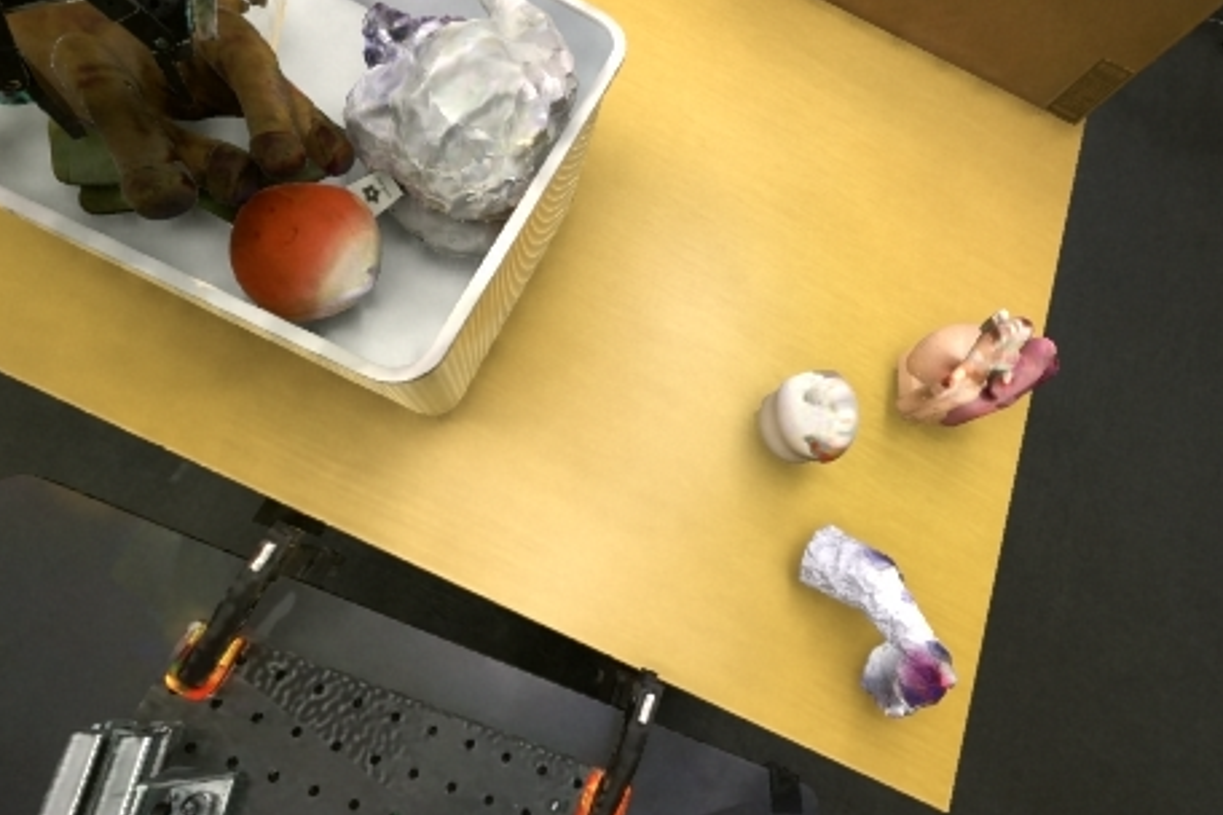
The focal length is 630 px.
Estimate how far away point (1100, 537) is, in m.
1.491
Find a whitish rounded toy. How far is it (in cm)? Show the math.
Pixel: (803, 432)
Endpoints: (808, 373), (808, 460)
Span in pixels = 460 − 373 = 87 px
Actual span ≈ 6.6 cm
Distance from the camera = focal length × actual span ÷ span in pixels = 630 × 6.6 ÷ 87 = 47.8 cm
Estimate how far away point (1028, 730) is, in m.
1.300
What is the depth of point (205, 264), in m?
0.390
